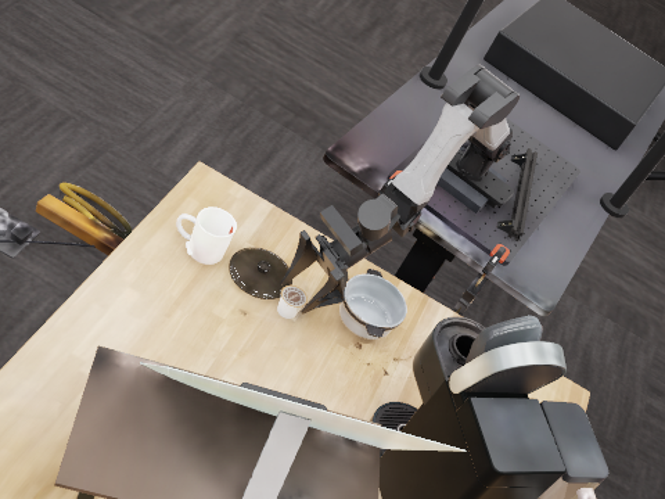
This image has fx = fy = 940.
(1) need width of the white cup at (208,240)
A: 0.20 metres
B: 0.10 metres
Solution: B: 0.10 metres
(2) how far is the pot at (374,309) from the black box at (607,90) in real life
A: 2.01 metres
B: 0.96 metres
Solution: B: 0.96 metres
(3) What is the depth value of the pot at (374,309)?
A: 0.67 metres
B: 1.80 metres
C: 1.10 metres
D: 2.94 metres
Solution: B: 1.80 metres
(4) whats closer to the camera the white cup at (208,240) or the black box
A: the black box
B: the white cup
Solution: B: the white cup
